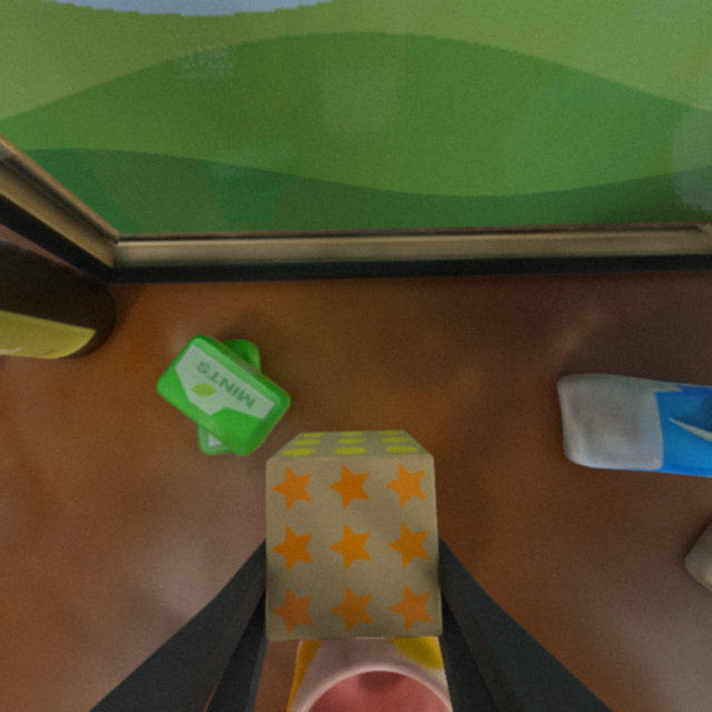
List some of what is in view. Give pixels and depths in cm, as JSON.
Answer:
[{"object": "small green box", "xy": [246, 392], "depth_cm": 20.4}, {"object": "blue tissue pack", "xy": [680, 424], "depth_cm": 16.4}, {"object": "patterned cube", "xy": [373, 525], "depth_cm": 9.2}]

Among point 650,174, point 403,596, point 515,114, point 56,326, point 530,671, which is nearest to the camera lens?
point 530,671

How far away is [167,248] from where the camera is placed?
9.03 inches

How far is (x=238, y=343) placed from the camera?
228mm

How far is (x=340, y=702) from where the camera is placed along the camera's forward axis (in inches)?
7.72

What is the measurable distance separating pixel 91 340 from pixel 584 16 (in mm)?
338

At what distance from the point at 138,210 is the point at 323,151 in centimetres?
13.1

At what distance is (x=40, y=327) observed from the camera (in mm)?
193

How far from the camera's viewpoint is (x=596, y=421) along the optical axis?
199 millimetres

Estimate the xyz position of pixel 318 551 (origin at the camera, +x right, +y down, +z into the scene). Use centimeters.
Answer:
(-1.2, 6.1, 9.1)

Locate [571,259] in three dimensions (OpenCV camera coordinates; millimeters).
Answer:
(174, -78, 236)

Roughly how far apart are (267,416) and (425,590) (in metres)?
0.143

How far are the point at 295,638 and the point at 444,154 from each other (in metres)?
0.217

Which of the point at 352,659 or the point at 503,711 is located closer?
the point at 503,711

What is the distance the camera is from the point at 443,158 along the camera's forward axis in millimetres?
160

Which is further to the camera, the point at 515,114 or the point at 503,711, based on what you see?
the point at 515,114

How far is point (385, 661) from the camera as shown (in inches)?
5.41

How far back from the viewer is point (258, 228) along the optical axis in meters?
0.211
